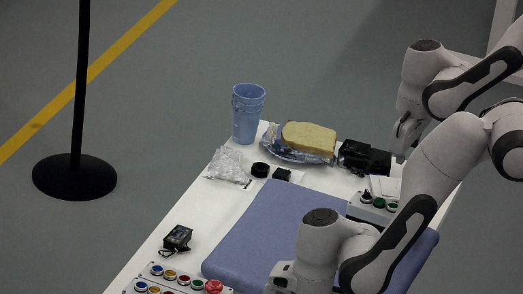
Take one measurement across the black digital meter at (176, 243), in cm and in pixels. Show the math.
Actual size ≈ 6.6 cm
Edge pixels: (164, 238), (189, 248)
Apparent size = √((189 − 164)² + (248 − 238)²) = 27 px
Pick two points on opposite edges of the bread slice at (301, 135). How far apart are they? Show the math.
Actual size ≈ 14.3 cm
Edge pixels: (282, 131), (335, 144)
Apparent size = √((335 − 282)² + (144 − 131)²) = 55 px
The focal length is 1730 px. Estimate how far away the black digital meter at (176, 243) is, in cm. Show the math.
Depth = focal length × actual size ÷ apparent size = 1730 × 6.6 ÷ 27 = 422.9 cm
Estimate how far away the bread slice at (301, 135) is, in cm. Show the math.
Depth = focal length × actual size ÷ apparent size = 1730 × 14.3 ÷ 55 = 449.8 cm
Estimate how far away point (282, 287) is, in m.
3.524
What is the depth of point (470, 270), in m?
5.485
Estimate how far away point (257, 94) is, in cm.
446.2
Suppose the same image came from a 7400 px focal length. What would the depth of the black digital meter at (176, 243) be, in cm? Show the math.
Depth = focal length × actual size ÷ apparent size = 7400 × 6.6 ÷ 27 = 1808.9 cm
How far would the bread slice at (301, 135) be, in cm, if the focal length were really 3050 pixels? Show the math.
Depth = focal length × actual size ÷ apparent size = 3050 × 14.3 ÷ 55 = 793.0 cm
